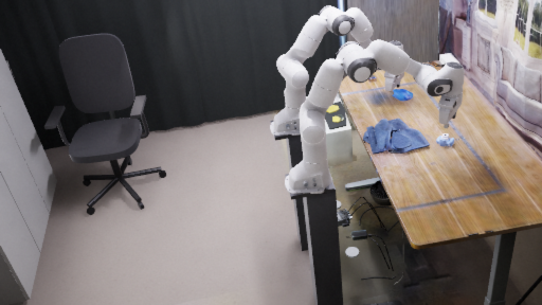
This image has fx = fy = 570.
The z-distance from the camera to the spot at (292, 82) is 2.8 m.
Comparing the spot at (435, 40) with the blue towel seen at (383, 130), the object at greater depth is the spot at (435, 40).
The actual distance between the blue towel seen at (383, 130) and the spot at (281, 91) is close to 2.0 m.
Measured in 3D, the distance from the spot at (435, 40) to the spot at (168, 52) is 2.2 m.
